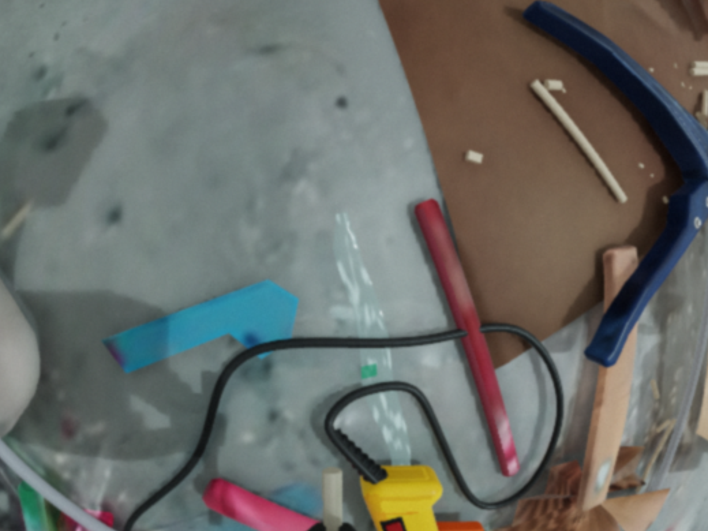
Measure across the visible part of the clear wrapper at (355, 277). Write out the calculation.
Real size ≈ 4.9 cm
Edges: (336, 214), (374, 338)
Size in the image = sqrt((374 - 336)^2 + (338 - 214)^2) = 130 px
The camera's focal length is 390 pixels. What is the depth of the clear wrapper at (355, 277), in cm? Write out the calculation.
Distance = focal length * real size / size in the image = 390 * 4.9 / 130 = 14.7 cm
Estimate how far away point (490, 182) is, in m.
0.147
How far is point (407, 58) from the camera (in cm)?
13.7
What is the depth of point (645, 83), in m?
0.133
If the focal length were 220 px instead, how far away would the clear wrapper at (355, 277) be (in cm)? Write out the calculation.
Distance = focal length * real size / size in the image = 220 * 4.9 / 130 = 8.3 cm
